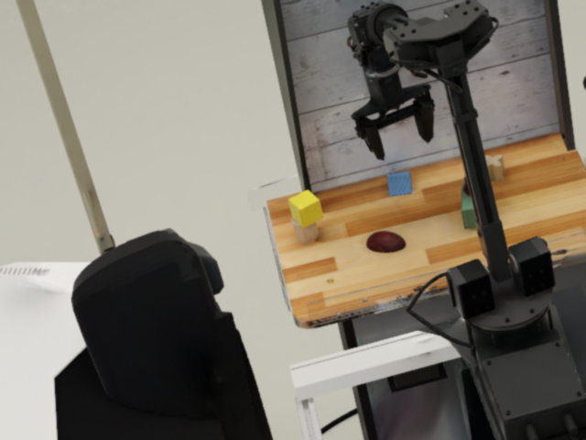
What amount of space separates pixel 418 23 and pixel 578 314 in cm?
38.5

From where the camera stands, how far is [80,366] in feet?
7.201

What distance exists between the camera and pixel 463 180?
7.396 feet

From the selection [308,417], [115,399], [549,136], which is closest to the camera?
[308,417]

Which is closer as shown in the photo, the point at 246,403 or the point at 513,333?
the point at 513,333

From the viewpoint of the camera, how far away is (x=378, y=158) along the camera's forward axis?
2122 mm

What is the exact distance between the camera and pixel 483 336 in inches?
74.67

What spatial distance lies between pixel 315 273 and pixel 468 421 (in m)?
0.274

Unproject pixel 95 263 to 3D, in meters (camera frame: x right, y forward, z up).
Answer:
(-0.236, 2.144, -0.052)

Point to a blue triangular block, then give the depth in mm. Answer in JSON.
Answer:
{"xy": [397, 181], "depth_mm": 2257}

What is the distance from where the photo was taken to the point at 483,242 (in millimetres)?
1859

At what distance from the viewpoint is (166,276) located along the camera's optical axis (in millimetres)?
2042

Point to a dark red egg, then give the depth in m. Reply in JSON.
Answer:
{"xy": [385, 241], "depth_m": 2.167}

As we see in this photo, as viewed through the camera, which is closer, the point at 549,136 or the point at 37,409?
the point at 37,409

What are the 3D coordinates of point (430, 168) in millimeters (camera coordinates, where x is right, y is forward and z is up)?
(176, 2287, 66)

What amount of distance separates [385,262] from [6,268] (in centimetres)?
53.7

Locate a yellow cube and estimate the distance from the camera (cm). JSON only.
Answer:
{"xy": [307, 208], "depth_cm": 217.8}

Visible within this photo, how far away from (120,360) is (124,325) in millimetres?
46

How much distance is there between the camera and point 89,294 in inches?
82.94

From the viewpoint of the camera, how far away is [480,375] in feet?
6.286
